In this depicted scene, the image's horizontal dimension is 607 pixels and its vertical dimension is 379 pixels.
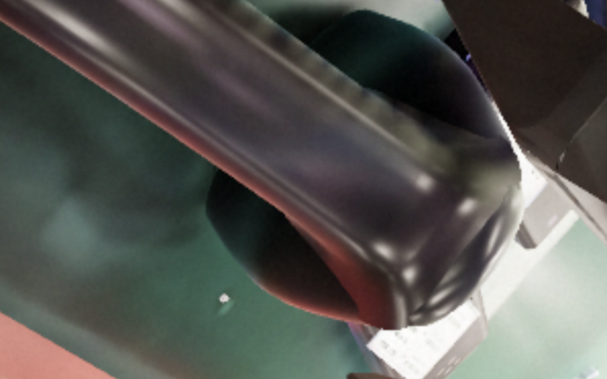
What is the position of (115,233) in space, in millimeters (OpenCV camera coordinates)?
(-43, 10, 292)

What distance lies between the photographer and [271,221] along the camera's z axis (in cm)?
27.3

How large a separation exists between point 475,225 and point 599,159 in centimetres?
7.1

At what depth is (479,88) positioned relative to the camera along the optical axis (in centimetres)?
27.1

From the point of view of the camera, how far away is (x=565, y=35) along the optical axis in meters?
0.18

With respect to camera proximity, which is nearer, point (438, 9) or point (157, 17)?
point (157, 17)

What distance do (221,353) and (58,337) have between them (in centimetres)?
7.7

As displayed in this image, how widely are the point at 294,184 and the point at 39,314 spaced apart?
3.77 inches

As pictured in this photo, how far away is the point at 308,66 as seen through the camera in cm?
21.2

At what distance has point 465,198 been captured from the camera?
242 mm

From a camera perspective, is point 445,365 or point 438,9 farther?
point 445,365

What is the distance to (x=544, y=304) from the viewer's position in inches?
22.78

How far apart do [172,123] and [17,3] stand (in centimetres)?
3.5

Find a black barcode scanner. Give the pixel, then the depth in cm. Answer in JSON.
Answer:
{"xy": [355, 214], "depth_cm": 23.3}

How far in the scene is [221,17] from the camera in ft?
0.63

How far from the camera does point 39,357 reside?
0.26 meters

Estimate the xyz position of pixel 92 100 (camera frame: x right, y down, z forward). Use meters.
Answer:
(-0.043, -0.018, 0.257)
